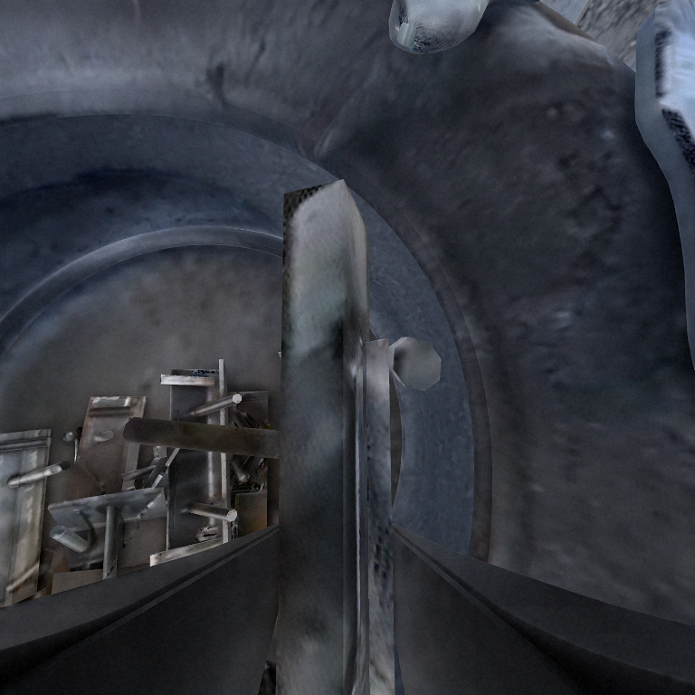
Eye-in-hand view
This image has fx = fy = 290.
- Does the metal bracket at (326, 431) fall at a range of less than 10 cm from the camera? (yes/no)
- yes
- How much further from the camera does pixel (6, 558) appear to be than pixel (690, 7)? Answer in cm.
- 12.8 cm
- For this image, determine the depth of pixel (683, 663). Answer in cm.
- 1.5 cm
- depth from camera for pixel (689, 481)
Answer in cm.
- 9.1 cm
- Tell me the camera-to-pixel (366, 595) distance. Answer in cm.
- 7.2 cm
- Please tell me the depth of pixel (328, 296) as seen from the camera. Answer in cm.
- 7.0 cm
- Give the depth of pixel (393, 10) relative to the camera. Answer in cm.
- 8.4 cm
